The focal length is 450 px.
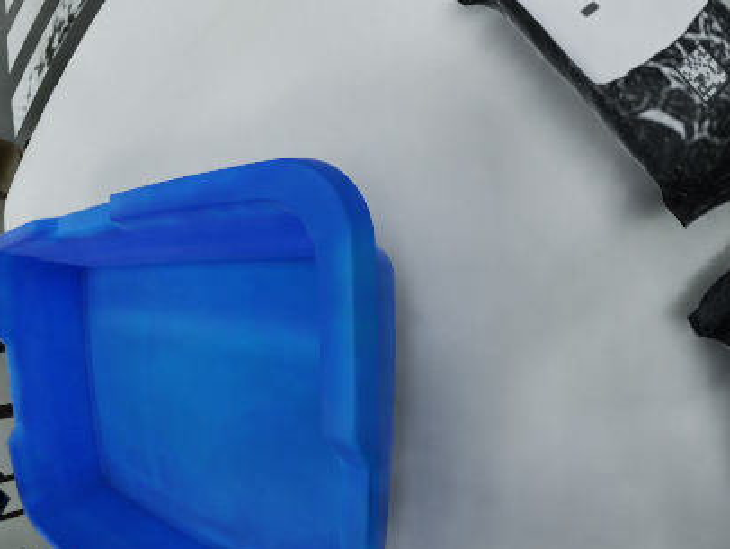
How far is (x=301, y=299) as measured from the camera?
0.211 meters

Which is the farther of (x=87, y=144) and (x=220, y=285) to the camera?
(x=87, y=144)

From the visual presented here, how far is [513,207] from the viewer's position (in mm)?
167

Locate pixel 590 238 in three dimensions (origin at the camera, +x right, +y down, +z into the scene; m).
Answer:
(0.083, -0.014, 0.153)

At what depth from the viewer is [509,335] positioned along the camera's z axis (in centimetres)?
16.8

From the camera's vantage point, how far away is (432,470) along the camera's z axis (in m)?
0.183

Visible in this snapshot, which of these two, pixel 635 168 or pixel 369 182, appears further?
pixel 369 182

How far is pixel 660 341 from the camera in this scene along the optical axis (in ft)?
0.460

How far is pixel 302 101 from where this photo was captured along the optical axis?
21.1 cm

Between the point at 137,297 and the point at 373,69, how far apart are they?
0.683ft

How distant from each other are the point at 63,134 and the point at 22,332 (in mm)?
191

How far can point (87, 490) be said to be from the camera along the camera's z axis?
29.7cm

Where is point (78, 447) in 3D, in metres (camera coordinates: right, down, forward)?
(-0.235, 0.142, 0.302)

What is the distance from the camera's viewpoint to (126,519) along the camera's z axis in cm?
27.0

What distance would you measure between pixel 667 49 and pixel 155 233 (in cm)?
20.5

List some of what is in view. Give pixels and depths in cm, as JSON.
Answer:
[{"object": "blue bin", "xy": [162, 315], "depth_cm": 26.3}]

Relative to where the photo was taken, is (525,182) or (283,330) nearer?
(525,182)

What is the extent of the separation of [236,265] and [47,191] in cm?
28.2
